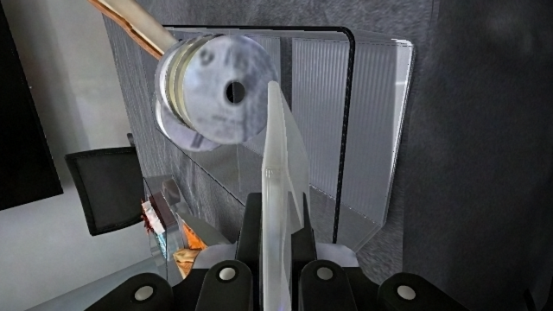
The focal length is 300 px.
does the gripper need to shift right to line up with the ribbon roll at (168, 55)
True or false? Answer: False.
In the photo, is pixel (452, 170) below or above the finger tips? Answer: Above.
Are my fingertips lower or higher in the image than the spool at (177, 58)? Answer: Lower.
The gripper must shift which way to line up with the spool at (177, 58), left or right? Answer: Left.
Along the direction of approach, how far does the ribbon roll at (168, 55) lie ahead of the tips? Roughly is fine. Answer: 17 centimeters.
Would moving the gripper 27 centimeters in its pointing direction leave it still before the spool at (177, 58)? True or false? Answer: False.
